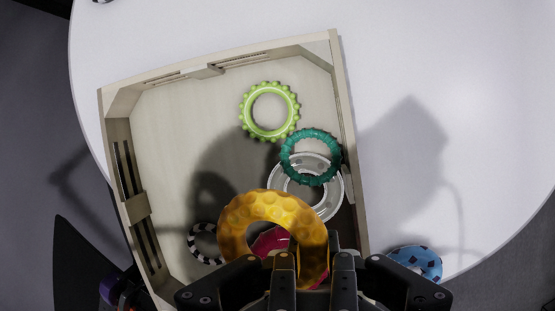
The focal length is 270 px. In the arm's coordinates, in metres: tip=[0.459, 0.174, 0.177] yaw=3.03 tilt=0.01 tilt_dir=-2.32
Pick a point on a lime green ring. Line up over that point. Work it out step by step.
Lime green ring: at (294, 113)
Spot straight below the gripper: (314, 198)
Offset right in the image ~ -0.022 m
Offset up in the image ~ 0.096 m
Image right, in the arm's axes = (cos(yaw), sin(yaw)) = (cos(3.03), sin(3.03)) = (-0.994, 0.111)
Image up, in the arm's axes = (-sin(yaw), cos(yaw)) = (-0.111, -0.994)
Move = offset right * image right + offset up * image up = -0.022 * (-0.994, 0.111) + 0.096 * (-0.111, -0.994) = (0.011, -0.098) m
Target = tip + move = (0.459, 0.174) + (0.011, -0.098) = (0.470, 0.076) m
Distance to move = sqrt(0.011**2 + (-0.098)**2) = 0.099 m
Lined up already (within 0.02 m)? 0.099 >= 0.02, so no
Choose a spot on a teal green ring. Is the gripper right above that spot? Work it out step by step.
Teal green ring: at (333, 143)
Spot straight below the gripper: (314, 198)
Offset right in the image ~ 0.020 m
Offset up in the image ~ 0.065 m
Image right, in the arm's axes = (cos(yaw), sin(yaw)) = (cos(3.03), sin(3.03)) = (-0.994, 0.111)
Image up, in the arm's axes = (-sin(yaw), cos(yaw)) = (-0.111, -0.994)
Move = offset right * image right + offset up * image up = 0.020 * (-0.994, 0.111) + 0.065 * (-0.111, -0.994) = (-0.027, -0.062) m
Target = tip + move = (0.459, 0.174) + (-0.027, -0.062) = (0.432, 0.112) m
Distance to move = sqrt((-0.027)**2 + (-0.062)**2) = 0.068 m
Lined up (within 0.02 m)? 0.068 >= 0.02, so no
